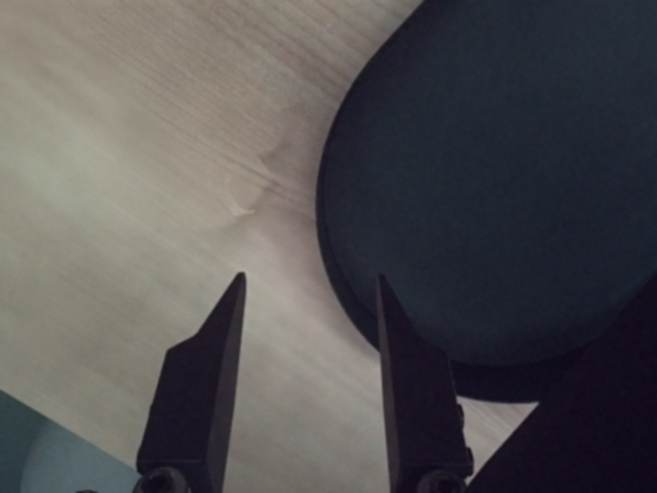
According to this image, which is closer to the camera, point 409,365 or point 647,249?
point 409,365

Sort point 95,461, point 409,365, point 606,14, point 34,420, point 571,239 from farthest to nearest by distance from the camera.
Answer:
point 34,420 > point 95,461 > point 571,239 > point 606,14 > point 409,365

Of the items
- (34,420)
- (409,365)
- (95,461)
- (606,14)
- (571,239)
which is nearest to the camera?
(409,365)

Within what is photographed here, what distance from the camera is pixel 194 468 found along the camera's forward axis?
3.94 inches

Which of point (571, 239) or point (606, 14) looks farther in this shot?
point (571, 239)

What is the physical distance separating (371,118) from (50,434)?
2.231ft

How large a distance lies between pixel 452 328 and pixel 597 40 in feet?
0.411

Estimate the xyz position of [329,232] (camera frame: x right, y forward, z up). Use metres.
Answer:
(0.000, 0.223, 0.006)

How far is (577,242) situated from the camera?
224 mm

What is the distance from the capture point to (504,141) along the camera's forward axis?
21.4cm

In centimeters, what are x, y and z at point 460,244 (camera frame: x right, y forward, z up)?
(5.4, 22.4, 0.1)

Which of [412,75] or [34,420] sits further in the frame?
[34,420]

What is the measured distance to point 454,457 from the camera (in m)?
0.099

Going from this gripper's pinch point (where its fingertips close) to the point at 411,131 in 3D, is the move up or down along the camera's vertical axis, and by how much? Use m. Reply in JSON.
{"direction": "up", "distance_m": 0.054}

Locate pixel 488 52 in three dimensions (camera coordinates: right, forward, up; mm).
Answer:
(60, 206, 73)

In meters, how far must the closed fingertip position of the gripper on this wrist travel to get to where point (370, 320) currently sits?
0.078

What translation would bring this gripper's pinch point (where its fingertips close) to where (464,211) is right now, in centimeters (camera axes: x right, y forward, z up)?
(6.0, 6.9, 2.4)

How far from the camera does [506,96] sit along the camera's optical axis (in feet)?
0.687

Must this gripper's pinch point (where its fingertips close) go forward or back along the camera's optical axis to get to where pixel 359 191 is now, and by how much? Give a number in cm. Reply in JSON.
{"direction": "forward", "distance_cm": 6.7}

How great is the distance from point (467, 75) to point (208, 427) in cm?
16.3

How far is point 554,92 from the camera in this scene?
0.686ft

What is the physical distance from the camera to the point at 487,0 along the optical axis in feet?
0.660

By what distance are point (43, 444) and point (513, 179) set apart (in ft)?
2.350

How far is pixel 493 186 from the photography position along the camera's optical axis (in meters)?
0.218

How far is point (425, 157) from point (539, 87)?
0.050m

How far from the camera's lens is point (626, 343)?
4.3 cm

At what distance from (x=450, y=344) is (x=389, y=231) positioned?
57mm
